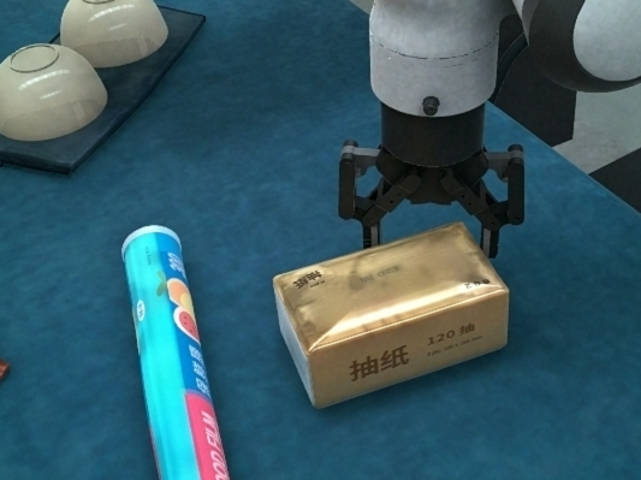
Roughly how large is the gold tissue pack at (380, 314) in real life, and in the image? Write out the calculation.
Real span ~ 16.7 cm
Opposite edges: (287, 345), (498, 276)
Span in the image = sqrt((498 - 287)**2 + (345 - 276)**2) = 222 px
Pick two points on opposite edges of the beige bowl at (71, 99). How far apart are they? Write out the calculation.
Real span ~ 10.0 cm
Opposite edges: (48, 44), (48, 139)
Span in the image = 139 - 44 = 95 px
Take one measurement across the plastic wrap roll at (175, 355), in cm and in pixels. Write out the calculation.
Real span ~ 4.7 cm
Opposite edges: (139, 363), (201, 350)
Span in the image = sqrt((201 - 139)**2 + (363 - 350)**2) = 63 px
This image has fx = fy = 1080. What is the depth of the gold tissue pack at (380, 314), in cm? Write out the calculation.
Depth = focal length * real span / span in the image = 1080 * 16.7 / 222 = 81.2 cm
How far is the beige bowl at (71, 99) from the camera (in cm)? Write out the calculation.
Depth = focal length * real span / span in the image = 1080 * 10.0 / 95 = 113.7 cm
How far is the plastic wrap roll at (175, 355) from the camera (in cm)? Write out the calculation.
Depth = focal length * real span / span in the image = 1080 * 4.7 / 63 = 80.6 cm
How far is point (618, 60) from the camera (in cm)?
61.5
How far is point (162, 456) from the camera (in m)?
0.738
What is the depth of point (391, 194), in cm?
81.1
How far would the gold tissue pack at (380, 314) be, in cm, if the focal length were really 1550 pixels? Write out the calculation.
Depth = focal length * real span / span in the image = 1550 * 16.7 / 222 = 116.6 cm
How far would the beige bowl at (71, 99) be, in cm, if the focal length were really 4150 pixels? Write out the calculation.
Depth = focal length * real span / span in the image = 4150 * 10.0 / 95 = 436.8 cm
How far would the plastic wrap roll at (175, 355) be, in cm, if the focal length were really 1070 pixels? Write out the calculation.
Depth = focal length * real span / span in the image = 1070 * 4.7 / 63 = 79.8 cm
